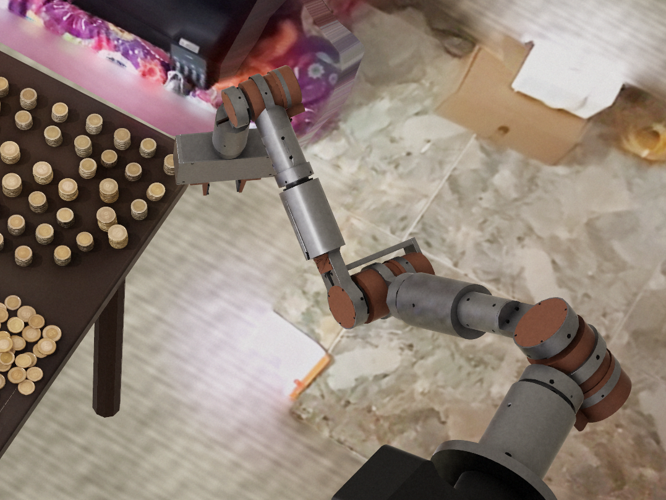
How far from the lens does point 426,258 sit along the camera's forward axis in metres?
4.199

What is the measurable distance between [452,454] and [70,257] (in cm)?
87.7

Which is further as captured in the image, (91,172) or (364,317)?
(91,172)

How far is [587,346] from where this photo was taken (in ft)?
12.717

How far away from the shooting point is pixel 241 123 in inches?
162.97

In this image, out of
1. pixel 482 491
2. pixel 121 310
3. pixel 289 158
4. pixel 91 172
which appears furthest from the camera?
pixel 121 310

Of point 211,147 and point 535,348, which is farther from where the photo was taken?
point 211,147

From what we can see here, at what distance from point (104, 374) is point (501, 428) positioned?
1.332 meters

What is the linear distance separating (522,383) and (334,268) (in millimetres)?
394

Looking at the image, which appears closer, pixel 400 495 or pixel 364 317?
pixel 400 495

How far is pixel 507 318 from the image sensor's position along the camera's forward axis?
3935 millimetres

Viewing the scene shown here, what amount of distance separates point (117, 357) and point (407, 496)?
1581 millimetres

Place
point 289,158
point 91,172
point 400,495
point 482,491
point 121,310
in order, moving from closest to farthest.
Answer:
point 400,495
point 482,491
point 289,158
point 91,172
point 121,310

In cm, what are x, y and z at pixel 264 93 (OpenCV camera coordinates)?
(-9.2, -21.1, 413.1)

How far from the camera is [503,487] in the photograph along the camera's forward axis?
3.778 m

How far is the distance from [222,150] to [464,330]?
1.531 ft

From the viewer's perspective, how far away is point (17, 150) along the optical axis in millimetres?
4521

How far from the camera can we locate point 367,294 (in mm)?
4145

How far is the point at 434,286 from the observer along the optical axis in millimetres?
4042

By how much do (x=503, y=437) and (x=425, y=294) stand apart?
12.07 inches

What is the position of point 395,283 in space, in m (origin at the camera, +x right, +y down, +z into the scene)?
(0.084, 0.045, 4.113)

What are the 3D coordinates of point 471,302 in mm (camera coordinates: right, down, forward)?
(180, 69, 3979)

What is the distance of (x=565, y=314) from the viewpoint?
386.4 centimetres
